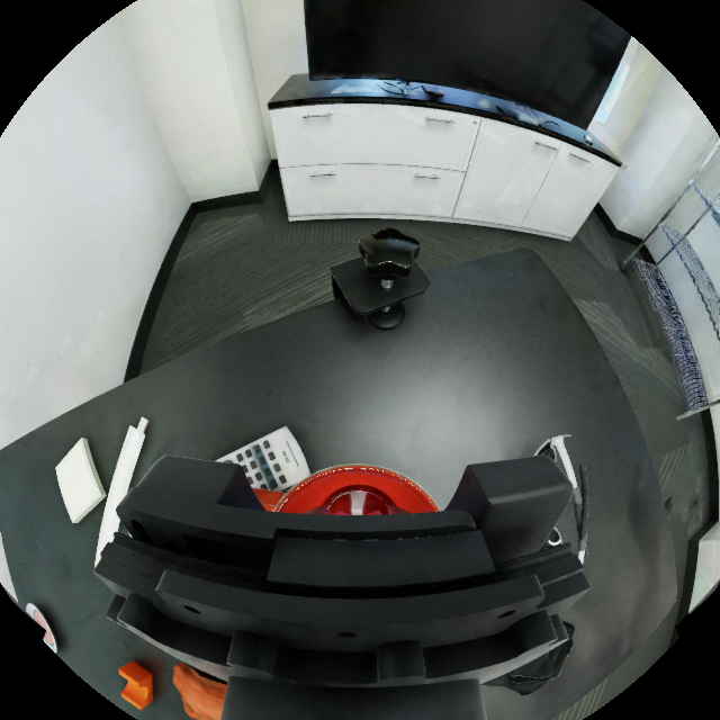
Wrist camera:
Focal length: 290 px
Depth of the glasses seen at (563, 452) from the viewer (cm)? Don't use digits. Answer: eighteen centimetres
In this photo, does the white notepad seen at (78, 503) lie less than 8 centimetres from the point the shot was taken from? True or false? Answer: false
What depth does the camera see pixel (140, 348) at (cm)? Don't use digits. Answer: one hundred fifteen centimetres
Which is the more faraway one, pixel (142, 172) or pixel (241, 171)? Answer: pixel (241, 171)
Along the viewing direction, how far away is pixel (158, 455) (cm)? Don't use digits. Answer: twenty-three centimetres
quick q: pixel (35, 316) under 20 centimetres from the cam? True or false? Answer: false
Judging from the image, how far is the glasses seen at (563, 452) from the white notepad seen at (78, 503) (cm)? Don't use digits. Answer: forty-nine centimetres
